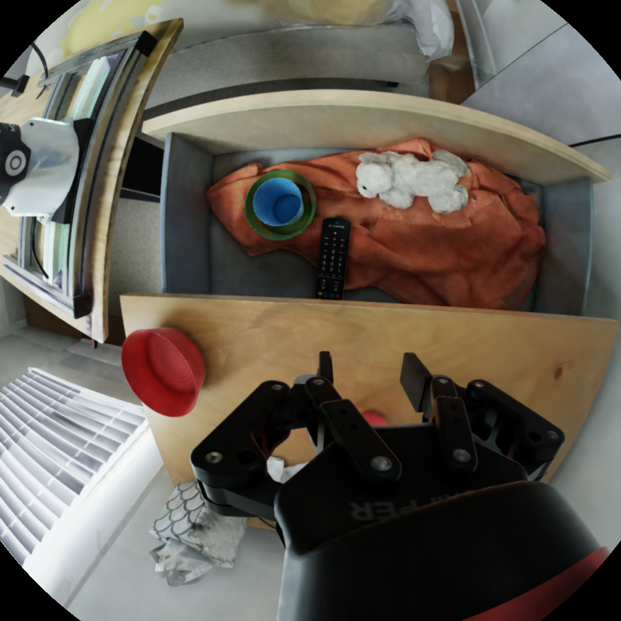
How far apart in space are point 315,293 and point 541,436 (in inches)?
18.03

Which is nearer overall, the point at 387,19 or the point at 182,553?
the point at 182,553

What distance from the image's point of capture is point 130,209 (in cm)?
101.7

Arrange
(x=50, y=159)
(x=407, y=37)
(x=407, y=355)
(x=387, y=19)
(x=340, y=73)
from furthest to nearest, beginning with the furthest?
(x=340, y=73) → (x=407, y=37) → (x=387, y=19) → (x=50, y=159) → (x=407, y=355)

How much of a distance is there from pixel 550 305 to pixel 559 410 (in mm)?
225

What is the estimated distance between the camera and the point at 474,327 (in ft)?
0.878

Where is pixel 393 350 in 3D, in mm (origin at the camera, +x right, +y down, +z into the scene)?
(92, 44, 285)

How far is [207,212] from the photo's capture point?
1.579 ft

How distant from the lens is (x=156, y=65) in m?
0.243

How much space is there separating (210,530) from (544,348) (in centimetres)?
56.3

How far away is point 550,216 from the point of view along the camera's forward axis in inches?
14.70

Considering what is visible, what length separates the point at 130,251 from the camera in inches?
42.27

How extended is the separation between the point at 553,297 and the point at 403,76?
0.843m

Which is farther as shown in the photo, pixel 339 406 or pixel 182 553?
pixel 182 553

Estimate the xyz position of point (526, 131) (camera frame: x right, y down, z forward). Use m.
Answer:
(0.306, -0.253, 0.226)

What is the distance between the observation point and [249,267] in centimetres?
51.0

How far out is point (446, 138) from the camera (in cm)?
31.9
